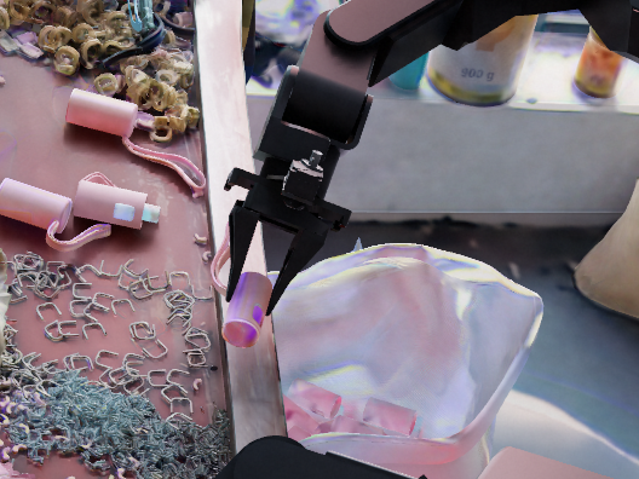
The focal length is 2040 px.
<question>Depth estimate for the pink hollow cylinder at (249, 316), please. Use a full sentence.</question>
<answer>As far as I can tell, the pink hollow cylinder at (249, 316) is 5.3 ft from the camera.</answer>
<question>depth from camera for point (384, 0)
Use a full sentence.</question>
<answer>The camera is separated from point (384, 0) by 5.6 ft.</answer>
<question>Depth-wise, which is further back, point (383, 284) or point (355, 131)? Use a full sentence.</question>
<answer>Between point (355, 131) and point (383, 284), the one that lies farther from the camera is point (383, 284).</answer>
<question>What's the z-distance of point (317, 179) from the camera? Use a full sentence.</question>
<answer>From where the picture was taken, point (317, 179) is about 5.2 ft away.</answer>
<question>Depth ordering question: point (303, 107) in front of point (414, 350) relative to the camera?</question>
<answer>Yes</answer>
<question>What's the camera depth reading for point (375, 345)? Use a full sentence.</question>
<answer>The camera sees point (375, 345) at a depth of 7.9 ft.</answer>
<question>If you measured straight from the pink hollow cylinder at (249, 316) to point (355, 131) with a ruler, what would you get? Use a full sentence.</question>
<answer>The direct distance between the pink hollow cylinder at (249, 316) and point (355, 131) works out to 0.6 ft.</answer>
